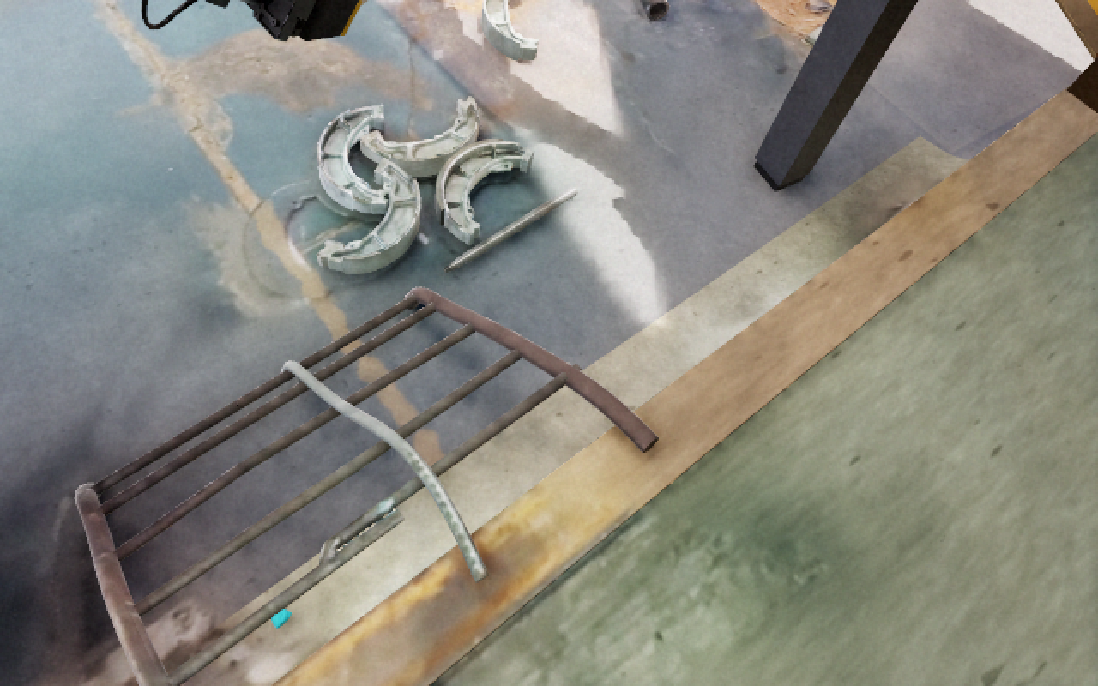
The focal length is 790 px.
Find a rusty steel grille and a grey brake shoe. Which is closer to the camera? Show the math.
Rusty steel grille: pixel (124, 606), depth ~ 42.7 cm
Grey brake shoe: pixel (503, 40), depth ~ 84.0 cm
Compare the depths: 42.7 < 84.0
Answer: rusty steel grille
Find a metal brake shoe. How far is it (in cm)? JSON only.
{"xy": [400, 215], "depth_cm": 71.4}
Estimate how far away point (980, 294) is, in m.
0.579
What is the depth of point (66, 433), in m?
0.593
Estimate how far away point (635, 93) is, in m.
0.854
